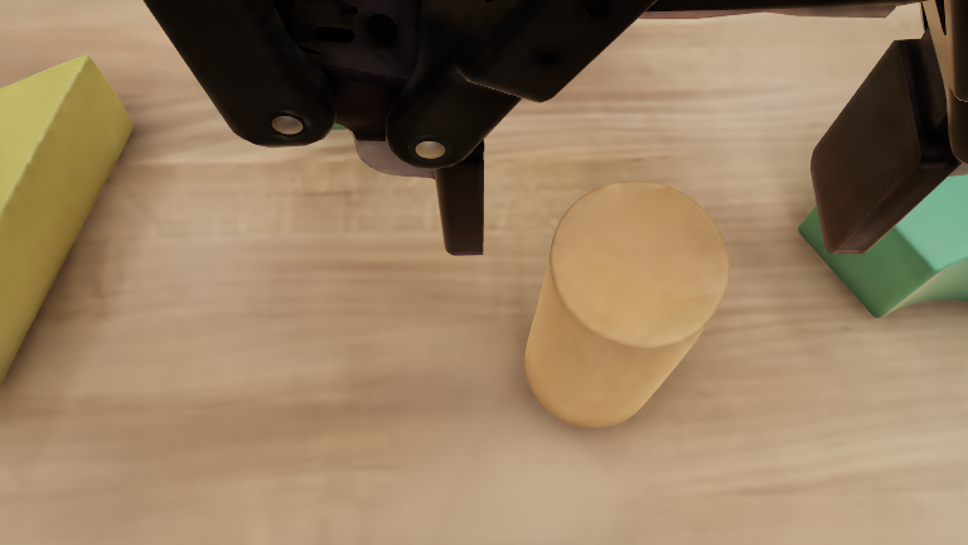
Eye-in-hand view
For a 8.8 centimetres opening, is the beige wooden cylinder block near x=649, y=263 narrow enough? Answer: Yes.
